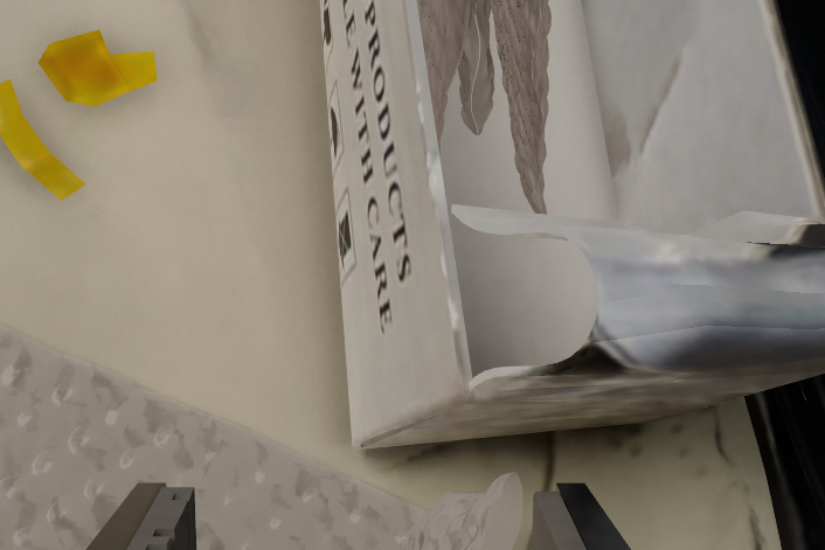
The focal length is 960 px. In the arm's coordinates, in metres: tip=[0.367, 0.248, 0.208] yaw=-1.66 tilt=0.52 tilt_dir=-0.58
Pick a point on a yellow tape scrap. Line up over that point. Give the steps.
Yellow tape scrap: pixel (96, 77)
Spot straight below the gripper: (229, 545)
Error right in the picture ≈ -0.042 m
Error up in the picture ≈ 0.127 m
Picture right, in the arm's axes = (cos(yaw), sin(yaw)) = (cos(-1.66), sin(-1.66)) = (-0.089, -0.996)
Picture up, in the arm's axes = (-sin(yaw), cos(yaw)) = (0.996, -0.089)
Move = error right × picture right + error up × picture up = -0.042 × (-0.089, -0.996) + 0.127 × (0.996, -0.089) = (0.130, 0.031) m
Goal = tip + move = (0.367, 0.248) + (0.130, 0.031) = (0.497, 0.279) m
Length of the move = √(0.130² + 0.031²) = 0.134 m
Lined up to begin with (within 0.02 m)? 0.134 ≥ 0.02, so no
